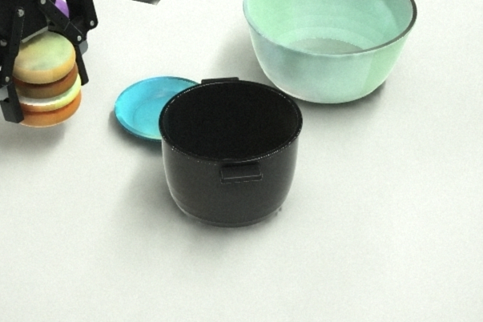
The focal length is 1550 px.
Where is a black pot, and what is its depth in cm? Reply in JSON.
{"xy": [247, 154], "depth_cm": 136.7}
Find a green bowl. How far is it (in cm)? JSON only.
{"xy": [298, 5], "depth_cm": 151.3}
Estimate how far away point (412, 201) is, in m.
1.331
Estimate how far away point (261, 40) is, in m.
1.410
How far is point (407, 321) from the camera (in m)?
1.211
